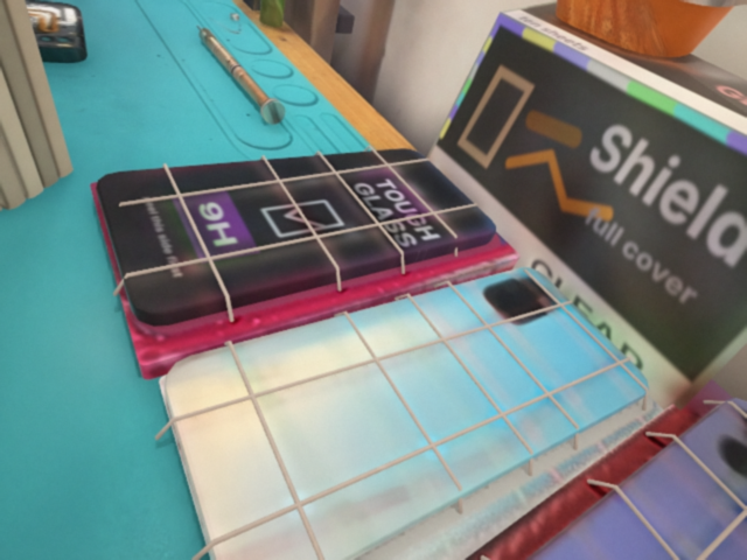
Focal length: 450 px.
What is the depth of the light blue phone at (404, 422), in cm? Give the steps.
Physical size ≈ 7.4 cm
Edge pixels: (373, 306), (430, 516)
Size in the image = √((430 − 373)² + (516 − 306)²) = 218 px
Depth = focal length × physical size / size in the image = 450 × 7.4 / 218 = 15.3 cm
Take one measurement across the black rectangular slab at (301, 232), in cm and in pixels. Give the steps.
Physical size ≈ 16.6 cm
Edge pixels: (113, 249), (488, 217)
Size in the image = √((488 − 113)² + (249 − 217)²) = 376 px
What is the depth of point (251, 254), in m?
0.172
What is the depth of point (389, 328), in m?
0.168
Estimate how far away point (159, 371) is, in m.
0.146
